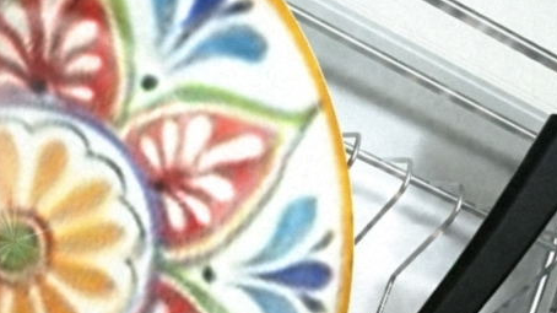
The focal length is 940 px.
Tell me: the silver wire dish rack located at <552, 59> or point <542, 9>, which is nearer the camera? the silver wire dish rack located at <552, 59>
How far away from the viewer does point <374, 220> sit, in millimeters? ~380 mm
Give the depth of point <248, 117> relative to the camera. Use millimeters. ~345 mm
Camera distance of point <43, 135>, in millimeters? ~304 mm
Distance from point <374, 220> to the silver wire dish rack located at <552, 59>, in millimeters? ~93 mm
Point <507, 31> — depth, in millimeters? ~365 mm
